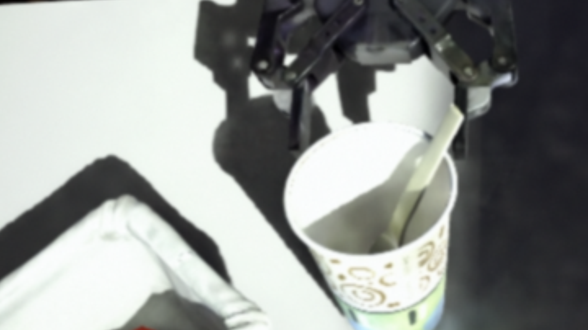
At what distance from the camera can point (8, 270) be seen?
0.565 m

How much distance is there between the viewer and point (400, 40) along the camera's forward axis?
0.453 metres

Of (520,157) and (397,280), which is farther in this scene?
(520,157)

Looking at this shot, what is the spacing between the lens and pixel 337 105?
0.606m

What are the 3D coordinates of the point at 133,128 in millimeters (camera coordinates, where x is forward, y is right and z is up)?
(636, -128, 29)

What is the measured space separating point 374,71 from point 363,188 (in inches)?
7.34

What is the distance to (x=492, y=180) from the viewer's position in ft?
1.739

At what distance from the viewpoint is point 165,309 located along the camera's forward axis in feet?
1.635

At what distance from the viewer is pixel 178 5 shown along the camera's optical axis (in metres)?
0.732

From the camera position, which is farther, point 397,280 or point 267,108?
point 267,108

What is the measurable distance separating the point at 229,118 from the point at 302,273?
161 mm

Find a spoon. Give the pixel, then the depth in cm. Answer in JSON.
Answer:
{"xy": [409, 208], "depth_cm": 42.5}

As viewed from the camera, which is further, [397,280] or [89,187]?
[89,187]

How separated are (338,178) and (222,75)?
238mm

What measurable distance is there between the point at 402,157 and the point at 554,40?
236 mm

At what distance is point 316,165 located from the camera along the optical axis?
0.432 m

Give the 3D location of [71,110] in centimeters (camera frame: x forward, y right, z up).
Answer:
(66.6, -18.5, 4.5)

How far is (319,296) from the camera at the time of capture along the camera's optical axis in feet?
1.636
